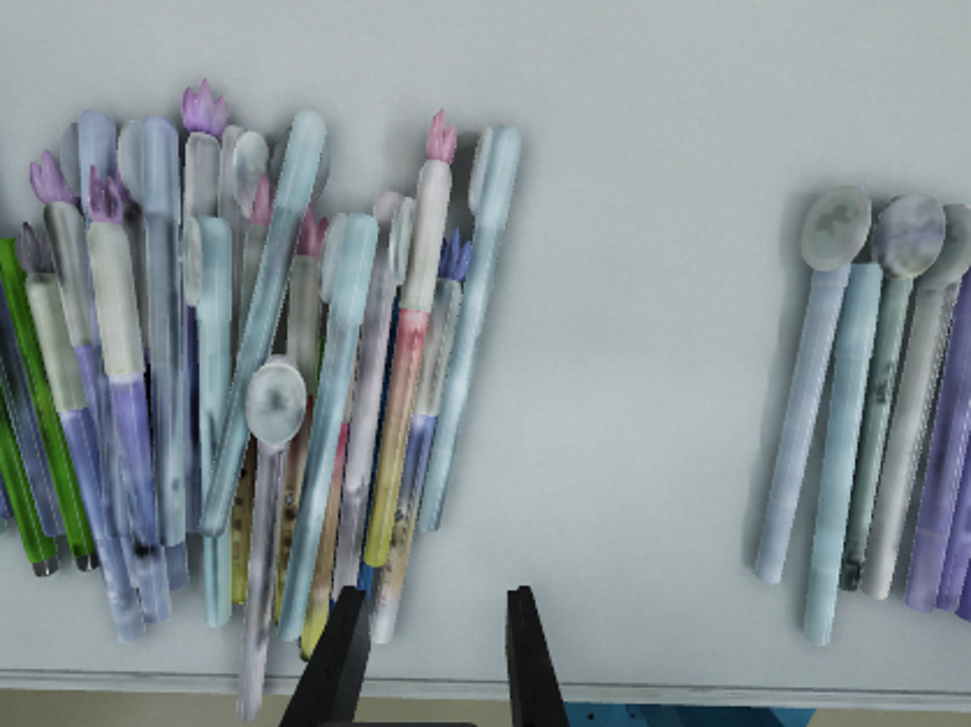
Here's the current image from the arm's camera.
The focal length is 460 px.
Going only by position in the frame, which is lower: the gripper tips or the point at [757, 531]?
The gripper tips are lower in the frame.
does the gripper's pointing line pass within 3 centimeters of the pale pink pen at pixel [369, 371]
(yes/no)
no
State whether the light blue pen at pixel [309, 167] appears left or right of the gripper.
Looks like left.
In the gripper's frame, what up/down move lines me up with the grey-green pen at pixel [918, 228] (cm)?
Move the gripper 11.4 centimeters up.
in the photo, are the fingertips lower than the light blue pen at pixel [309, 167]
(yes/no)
Yes.
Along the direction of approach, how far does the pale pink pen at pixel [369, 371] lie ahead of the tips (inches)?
About 1.6 inches.
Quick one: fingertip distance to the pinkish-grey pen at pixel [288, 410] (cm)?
8.3 centimeters in a straight line.
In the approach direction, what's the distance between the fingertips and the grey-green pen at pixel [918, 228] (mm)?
54 millimeters more.
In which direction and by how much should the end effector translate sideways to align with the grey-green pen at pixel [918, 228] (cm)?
It comes to 16.4 centimeters to the right.
